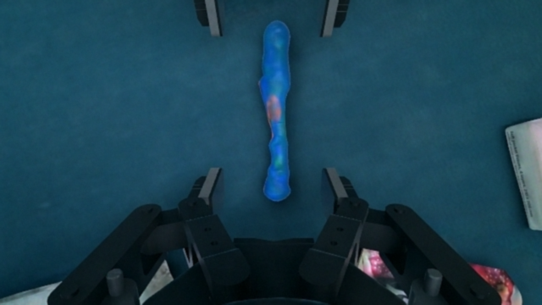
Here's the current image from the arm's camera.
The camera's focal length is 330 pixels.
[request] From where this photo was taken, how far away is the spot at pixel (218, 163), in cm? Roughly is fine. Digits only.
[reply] 24
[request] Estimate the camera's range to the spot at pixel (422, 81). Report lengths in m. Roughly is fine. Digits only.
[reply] 0.25
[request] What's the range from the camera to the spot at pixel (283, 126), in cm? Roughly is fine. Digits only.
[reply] 23
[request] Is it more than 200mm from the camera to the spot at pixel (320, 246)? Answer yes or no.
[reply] no
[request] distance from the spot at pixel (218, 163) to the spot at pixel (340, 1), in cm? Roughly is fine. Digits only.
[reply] 13
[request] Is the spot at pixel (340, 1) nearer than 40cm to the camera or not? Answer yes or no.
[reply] yes
